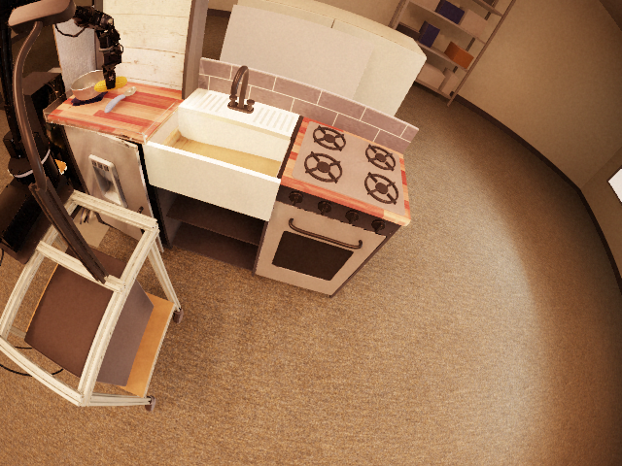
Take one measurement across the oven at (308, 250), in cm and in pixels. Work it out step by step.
Physical size ~ 28.8 cm
Edges: (265, 237), (358, 266)
Size in the image = sqrt((358 - 265)**2 + (266 - 237)**2) = 97 px
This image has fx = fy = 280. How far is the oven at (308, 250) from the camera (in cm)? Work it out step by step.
Depth = focal length * physical size / size in the image = 280 * 28.8 / 97 = 83.1 cm
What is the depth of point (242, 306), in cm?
91.9
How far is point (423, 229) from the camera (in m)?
1.411
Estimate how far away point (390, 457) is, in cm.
73.0
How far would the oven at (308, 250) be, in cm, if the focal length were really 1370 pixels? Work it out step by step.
Depth = focal length * physical size / size in the image = 1370 * 28.8 / 97 = 406.8 cm
